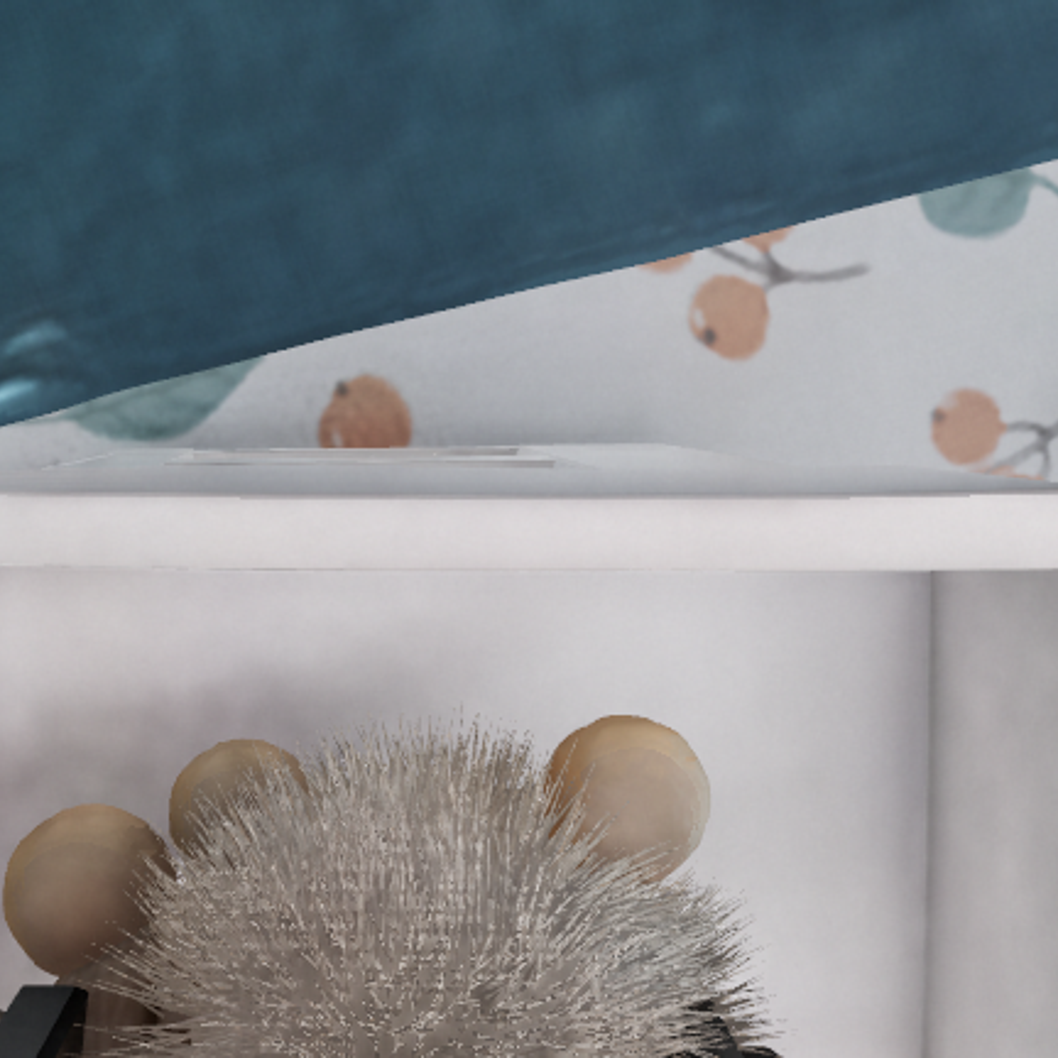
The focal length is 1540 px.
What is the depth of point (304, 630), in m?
0.212
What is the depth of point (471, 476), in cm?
20.2
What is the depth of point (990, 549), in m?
0.163
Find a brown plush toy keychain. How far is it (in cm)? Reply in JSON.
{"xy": [471, 902], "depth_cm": 13.2}
